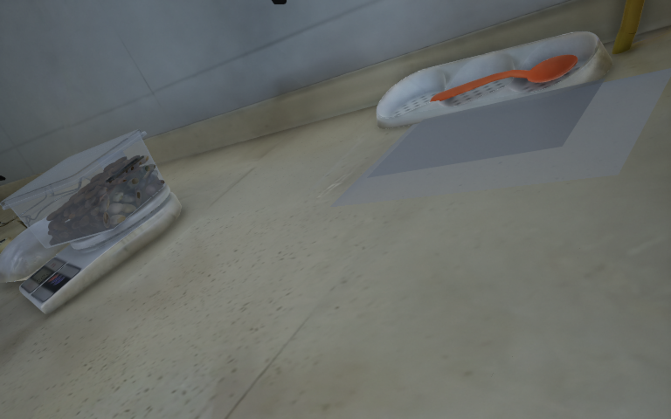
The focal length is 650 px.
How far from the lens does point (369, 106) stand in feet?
2.873

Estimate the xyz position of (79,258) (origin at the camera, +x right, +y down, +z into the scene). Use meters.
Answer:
(-0.314, 0.060, 0.791)

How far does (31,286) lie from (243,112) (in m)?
0.405

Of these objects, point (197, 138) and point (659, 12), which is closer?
point (659, 12)

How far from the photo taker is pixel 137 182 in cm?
79.7

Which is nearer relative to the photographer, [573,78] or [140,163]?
[573,78]

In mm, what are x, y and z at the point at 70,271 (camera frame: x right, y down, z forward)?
(-315, 73, 768)

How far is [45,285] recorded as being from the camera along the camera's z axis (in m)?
0.774

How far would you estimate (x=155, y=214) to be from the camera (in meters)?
0.794

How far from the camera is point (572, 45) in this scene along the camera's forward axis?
646 millimetres

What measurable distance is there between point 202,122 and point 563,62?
643 mm

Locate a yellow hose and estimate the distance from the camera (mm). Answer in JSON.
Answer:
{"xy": [626, 24], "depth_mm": 601}

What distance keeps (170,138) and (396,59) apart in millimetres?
514

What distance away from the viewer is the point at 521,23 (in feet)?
2.314

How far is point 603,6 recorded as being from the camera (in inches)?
25.64

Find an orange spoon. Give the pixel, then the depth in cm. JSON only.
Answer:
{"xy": [554, 72], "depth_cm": 63.4}

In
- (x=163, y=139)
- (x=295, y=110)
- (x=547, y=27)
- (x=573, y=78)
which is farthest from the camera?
(x=163, y=139)

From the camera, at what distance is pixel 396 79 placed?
834 mm

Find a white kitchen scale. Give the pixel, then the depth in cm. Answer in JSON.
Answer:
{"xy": [52, 275], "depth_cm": 79.4}

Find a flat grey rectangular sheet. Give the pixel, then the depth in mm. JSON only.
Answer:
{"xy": [447, 147], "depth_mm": 576}

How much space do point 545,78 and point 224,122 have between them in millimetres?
577

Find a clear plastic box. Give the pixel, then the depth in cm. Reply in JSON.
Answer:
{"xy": [67, 205], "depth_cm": 76.2}
